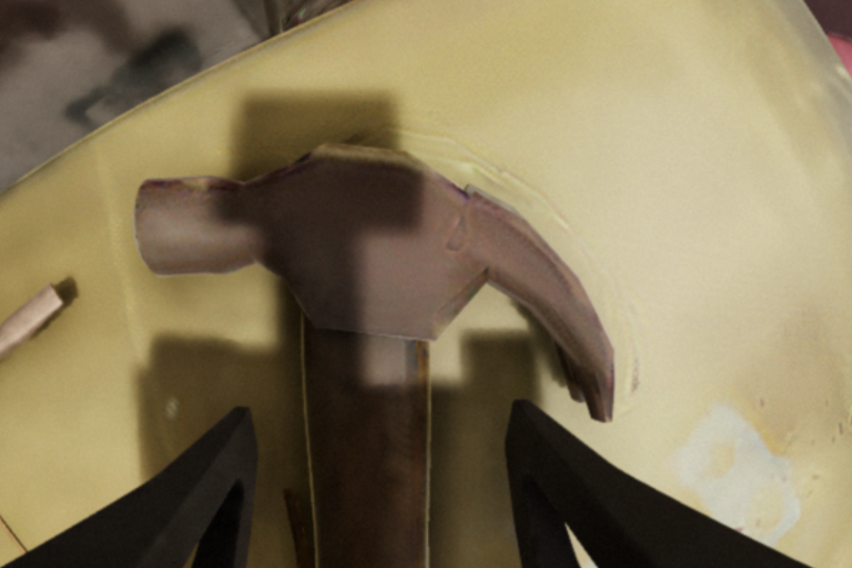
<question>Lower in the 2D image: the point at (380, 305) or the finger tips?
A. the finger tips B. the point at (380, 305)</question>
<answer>A</answer>
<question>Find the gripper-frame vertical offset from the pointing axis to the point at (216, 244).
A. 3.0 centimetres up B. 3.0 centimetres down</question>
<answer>A</answer>
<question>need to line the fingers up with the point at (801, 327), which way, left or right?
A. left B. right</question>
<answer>B</answer>
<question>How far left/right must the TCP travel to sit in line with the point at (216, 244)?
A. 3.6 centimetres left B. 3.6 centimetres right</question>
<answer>A</answer>
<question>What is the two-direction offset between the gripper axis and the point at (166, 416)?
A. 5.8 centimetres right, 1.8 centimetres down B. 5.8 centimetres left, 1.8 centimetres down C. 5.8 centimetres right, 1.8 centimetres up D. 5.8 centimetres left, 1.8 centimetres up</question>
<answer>B</answer>
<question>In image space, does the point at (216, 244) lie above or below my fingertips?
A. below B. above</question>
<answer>B</answer>
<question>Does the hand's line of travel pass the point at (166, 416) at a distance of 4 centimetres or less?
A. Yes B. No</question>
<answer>B</answer>
